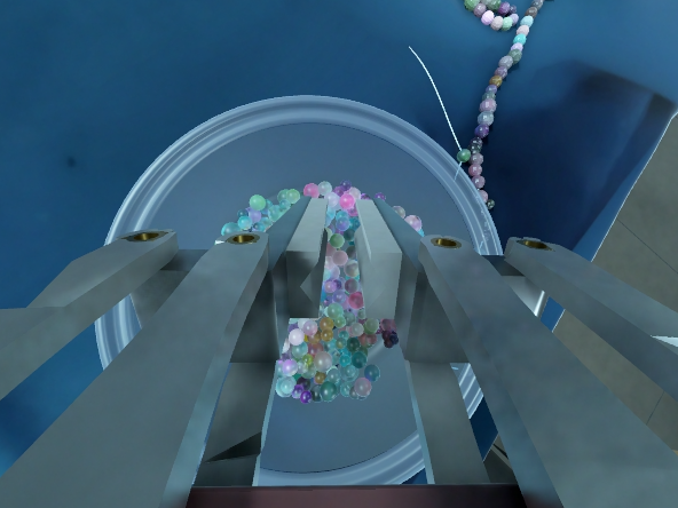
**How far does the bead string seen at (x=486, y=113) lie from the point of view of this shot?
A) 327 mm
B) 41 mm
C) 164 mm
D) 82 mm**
C

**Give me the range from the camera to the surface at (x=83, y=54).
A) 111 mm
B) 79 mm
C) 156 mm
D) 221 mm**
C

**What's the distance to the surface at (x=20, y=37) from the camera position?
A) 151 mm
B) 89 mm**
A

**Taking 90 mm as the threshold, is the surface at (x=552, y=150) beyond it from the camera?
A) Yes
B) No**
A

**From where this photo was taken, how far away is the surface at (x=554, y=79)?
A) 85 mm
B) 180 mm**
B

